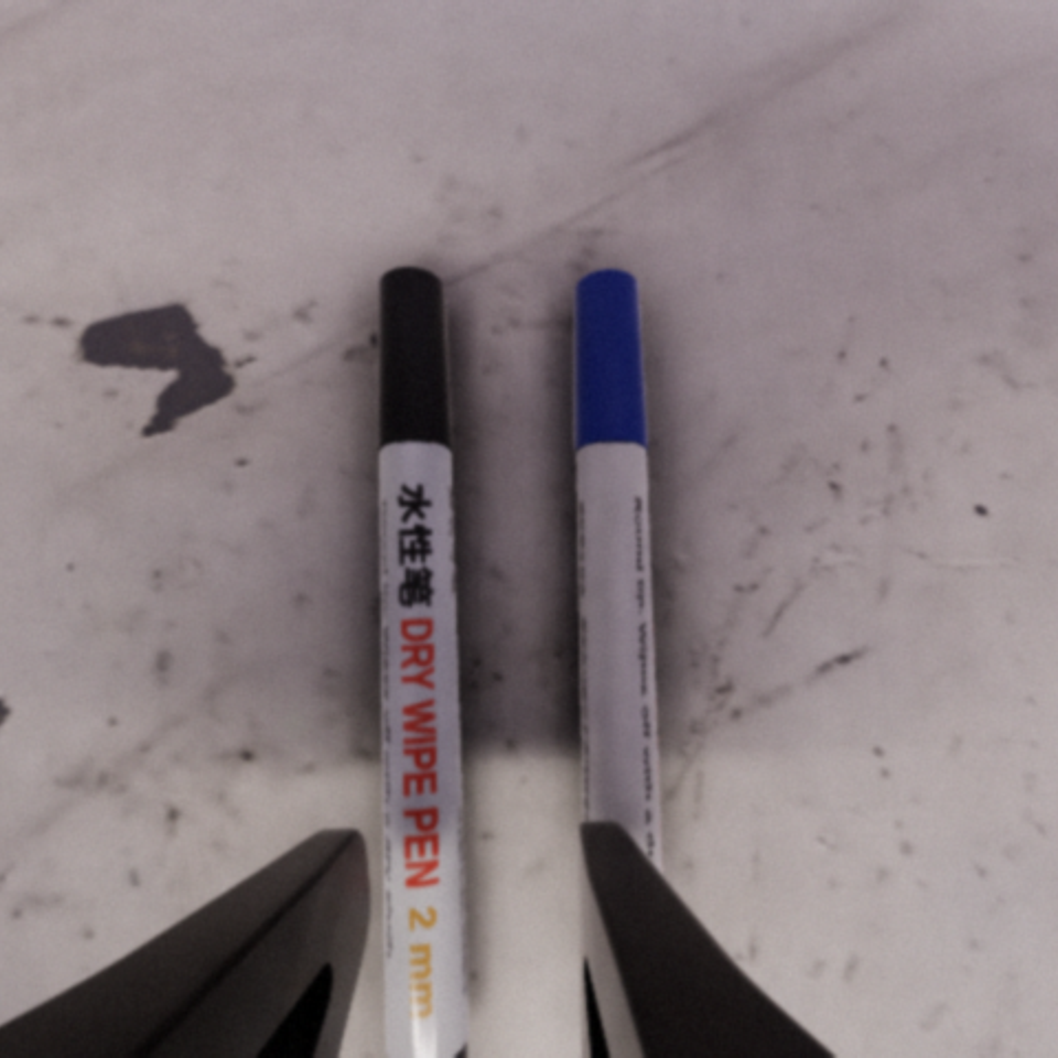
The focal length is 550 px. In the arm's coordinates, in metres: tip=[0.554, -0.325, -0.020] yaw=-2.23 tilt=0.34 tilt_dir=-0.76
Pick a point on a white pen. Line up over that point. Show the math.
White pen: at (408, 655)
Where the gripper would land: (478, 802)
Error right in the picture ≈ -0.011 m
Error up in the picture ≈ 0.027 m
Picture right, in the arm's axes = (cos(yaw), sin(yaw)) = (cos(-2.23), sin(-2.23)) = (-0.612, -0.790)
Picture up, in the arm's axes = (-sin(yaw), cos(yaw)) = (0.790, -0.612)
Move = error right * picture right + error up * picture up = -0.011 * (-0.612, -0.790) + 0.027 * (0.790, -0.612) = (0.028, -0.008) m
New position = tip + move = (0.554, -0.325) + (0.028, -0.008) = (0.582, -0.333) m
Length of the move = sqrt(0.028^2 + (-0.008)^2) = 0.029 m
Lined up before the move (within 0.02 m)? 0.029 >= 0.02, so no
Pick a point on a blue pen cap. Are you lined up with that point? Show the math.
Blue pen cap: at (598, 419)
Where the gripper would land: (478, 802)
Error right in the picture ≈ 0.022 m
Error up in the picture ≈ 0.069 m
Picture right, in the arm's axes = (cos(yaw), sin(yaw)) = (cos(-2.23), sin(-2.23)) = (-0.612, -0.790)
Picture up, in the arm's axes = (-sin(yaw), cos(yaw)) = (0.790, -0.612)
Move = error right * picture right + error up * picture up = 0.022 * (-0.612, -0.790) + 0.069 * (0.790, -0.612) = (0.041, -0.060) m
New position = tip + move = (0.554, -0.325) + (0.041, -0.060) = (0.595, -0.385) m
Length of the move = sqrt(0.041^2 + (-0.060)^2) = 0.073 m
Lined up (within 0.02 m)? 0.073 >= 0.02, so no
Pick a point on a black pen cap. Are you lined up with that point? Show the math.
Black pen cap: at (419, 338)
Where the gripper would land: (478, 802)
Error right in the picture ≈ -0.010 m
Error up in the picture ≈ 0.083 m
Picture right, in the arm's axes = (cos(yaw), sin(yaw)) = (cos(-2.23), sin(-2.23)) = (-0.612, -0.790)
Picture up, in the arm's axes = (-sin(yaw), cos(yaw)) = (0.790, -0.612)
Move = error right * picture right + error up * picture up = -0.010 * (-0.612, -0.790) + 0.083 * (0.790, -0.612) = (0.072, -0.043) m
New position = tip + move = (0.554, -0.325) + (0.072, -0.043) = (0.626, -0.368) m
Length of the move = sqrt(0.072^2 + (-0.043)^2) = 0.084 m
Lined up (within 0.02 m)? 0.084 >= 0.02, so no
